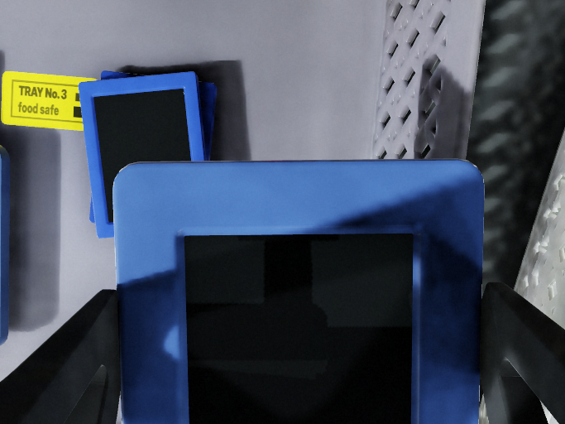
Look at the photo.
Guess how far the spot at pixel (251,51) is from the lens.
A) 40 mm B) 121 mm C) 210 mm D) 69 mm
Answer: C
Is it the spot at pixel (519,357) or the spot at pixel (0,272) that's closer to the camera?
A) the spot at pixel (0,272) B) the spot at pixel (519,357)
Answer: B
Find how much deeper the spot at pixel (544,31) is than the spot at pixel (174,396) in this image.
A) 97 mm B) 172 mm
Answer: A
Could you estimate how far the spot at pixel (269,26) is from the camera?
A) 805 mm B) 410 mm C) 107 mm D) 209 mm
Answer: D
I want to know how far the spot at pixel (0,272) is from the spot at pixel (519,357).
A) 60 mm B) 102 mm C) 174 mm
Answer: C
